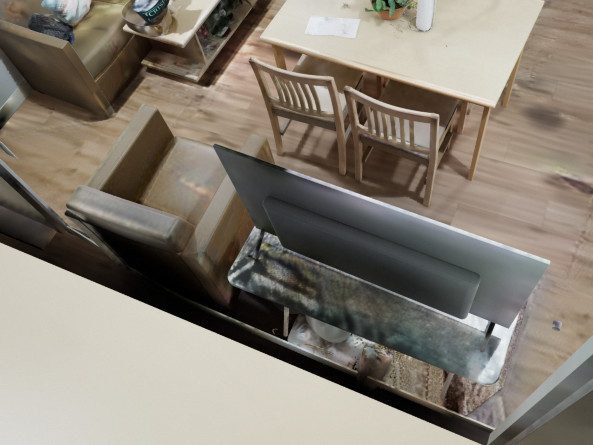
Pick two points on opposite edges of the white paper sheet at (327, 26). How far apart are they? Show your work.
True span ≈ 27.9 cm
Opposite edges: (307, 24), (357, 29)
Span in the image = √((357 - 307)² + (29 - 24)²) = 50 px
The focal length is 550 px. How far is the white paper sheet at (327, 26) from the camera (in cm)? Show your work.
Distance = focal length · true span / span in the image = 550 · 27.9 / 50 = 306.9 cm
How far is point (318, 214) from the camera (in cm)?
191.9
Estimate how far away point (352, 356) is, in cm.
283.0
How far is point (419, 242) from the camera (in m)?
1.74
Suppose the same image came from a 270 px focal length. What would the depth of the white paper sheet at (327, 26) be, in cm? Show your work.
Distance = focal length · true span / span in the image = 270 · 27.9 / 50 = 150.7 cm
